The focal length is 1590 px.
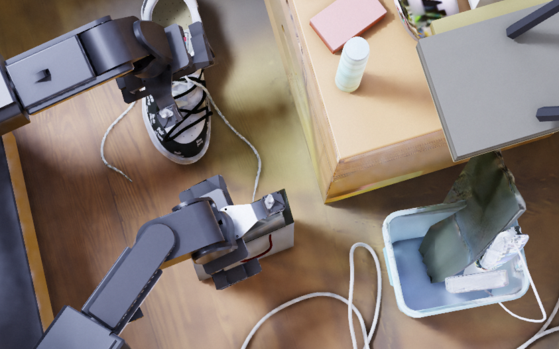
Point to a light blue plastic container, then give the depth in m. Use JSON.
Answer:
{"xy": [426, 295], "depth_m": 2.417}

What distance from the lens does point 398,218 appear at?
89.69 inches

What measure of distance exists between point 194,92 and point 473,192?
17.96 inches

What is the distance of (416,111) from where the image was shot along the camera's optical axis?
2.00 metres

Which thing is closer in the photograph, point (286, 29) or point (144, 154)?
point (286, 29)

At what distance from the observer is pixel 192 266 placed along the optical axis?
7.933 feet

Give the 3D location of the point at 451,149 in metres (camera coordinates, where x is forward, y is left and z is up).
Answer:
(1.900, -0.206, 0.030)

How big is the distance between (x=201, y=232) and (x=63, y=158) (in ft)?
1.55

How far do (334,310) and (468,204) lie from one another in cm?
28.6

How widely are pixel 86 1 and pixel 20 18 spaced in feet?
0.35

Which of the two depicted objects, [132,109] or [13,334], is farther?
[132,109]

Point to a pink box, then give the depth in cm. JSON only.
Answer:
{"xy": [353, 7], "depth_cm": 199.7}

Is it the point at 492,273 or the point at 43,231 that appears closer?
the point at 492,273

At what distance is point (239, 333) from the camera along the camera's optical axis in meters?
2.40

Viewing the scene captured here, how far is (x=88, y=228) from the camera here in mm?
2424

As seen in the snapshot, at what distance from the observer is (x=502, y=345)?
94.93 inches

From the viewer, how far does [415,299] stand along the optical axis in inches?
95.10

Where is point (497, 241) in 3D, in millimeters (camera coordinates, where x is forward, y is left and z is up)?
(2216, -305, -94)

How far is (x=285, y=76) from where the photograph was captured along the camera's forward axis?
2477 mm
